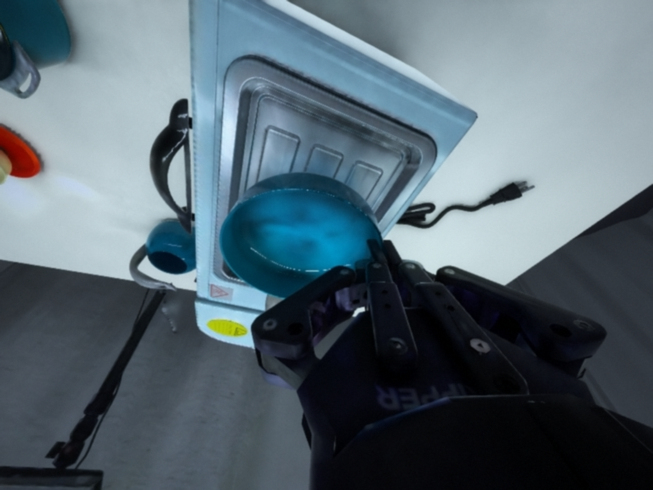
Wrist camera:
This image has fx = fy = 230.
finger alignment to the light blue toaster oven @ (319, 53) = 4.2 centimetres left / 11.9 centimetres up
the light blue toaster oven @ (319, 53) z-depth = 13.0 centimetres
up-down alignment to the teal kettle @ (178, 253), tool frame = 12.7 centimetres down
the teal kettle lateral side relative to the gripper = left
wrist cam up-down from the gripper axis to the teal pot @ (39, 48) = 16.4 centimetres up
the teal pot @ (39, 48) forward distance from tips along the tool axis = 15.4 centimetres
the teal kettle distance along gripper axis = 24.7 centimetres
